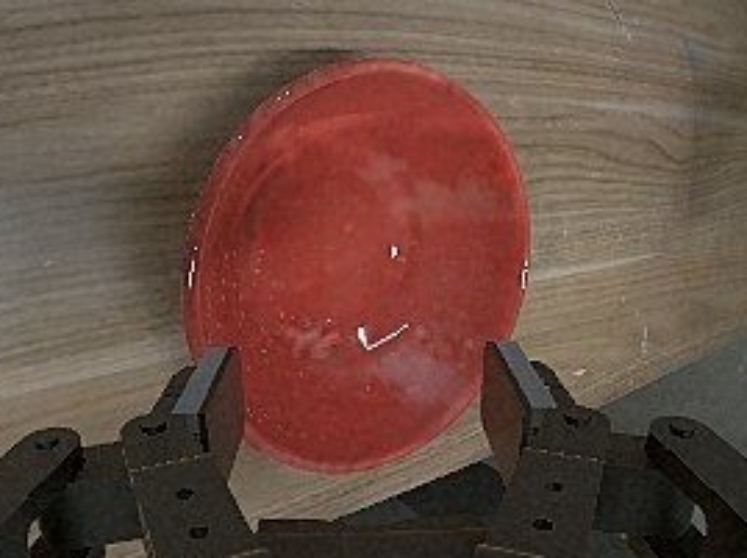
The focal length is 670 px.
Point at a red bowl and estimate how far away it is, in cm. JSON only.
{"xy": [395, 231], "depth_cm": 31.4}
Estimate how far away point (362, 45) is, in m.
0.282
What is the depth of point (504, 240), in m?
0.300
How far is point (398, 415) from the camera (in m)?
0.297
